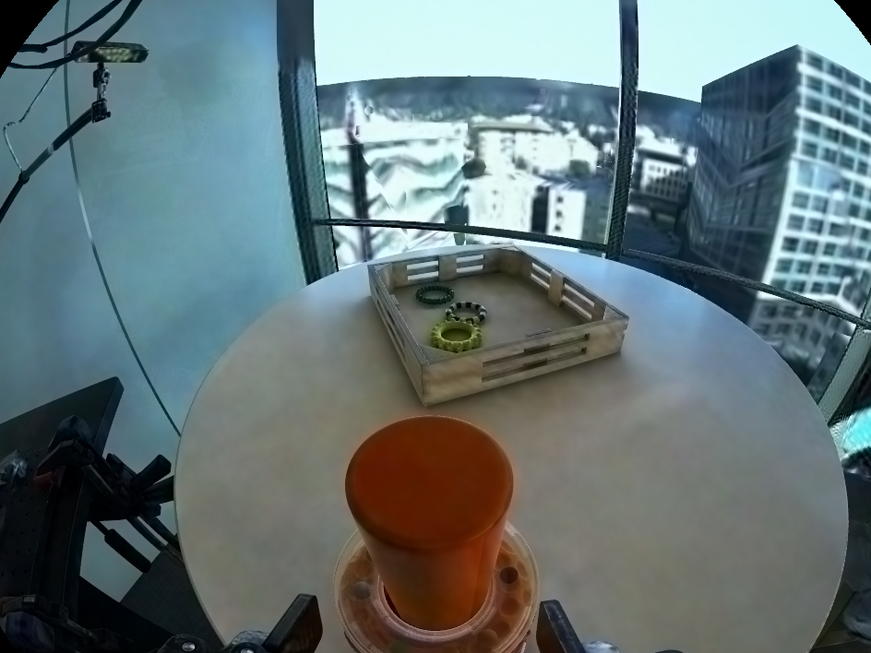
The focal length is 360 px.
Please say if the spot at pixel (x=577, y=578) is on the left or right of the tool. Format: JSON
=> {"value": "right"}
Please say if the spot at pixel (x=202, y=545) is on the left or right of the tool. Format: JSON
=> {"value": "left"}
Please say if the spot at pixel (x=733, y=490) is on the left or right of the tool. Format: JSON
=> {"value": "right"}
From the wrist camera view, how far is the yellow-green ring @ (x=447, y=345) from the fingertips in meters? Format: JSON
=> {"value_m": 0.346}
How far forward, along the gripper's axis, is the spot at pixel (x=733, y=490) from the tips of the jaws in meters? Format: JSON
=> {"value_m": 0.137}
